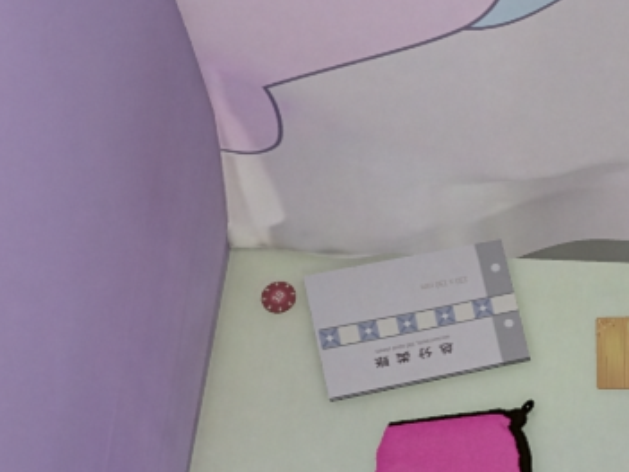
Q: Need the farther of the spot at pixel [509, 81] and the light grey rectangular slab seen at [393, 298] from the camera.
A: light grey rectangular slab seen at [393, 298]
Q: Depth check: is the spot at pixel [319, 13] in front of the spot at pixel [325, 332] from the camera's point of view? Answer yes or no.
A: Yes.
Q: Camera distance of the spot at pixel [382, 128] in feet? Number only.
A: 5.1
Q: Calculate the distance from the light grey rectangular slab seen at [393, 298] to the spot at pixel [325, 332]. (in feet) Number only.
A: 0.3
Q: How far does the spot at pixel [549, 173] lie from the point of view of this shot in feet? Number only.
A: 5.3
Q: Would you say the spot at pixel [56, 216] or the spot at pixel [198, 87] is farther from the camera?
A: spot at pixel [198, 87]
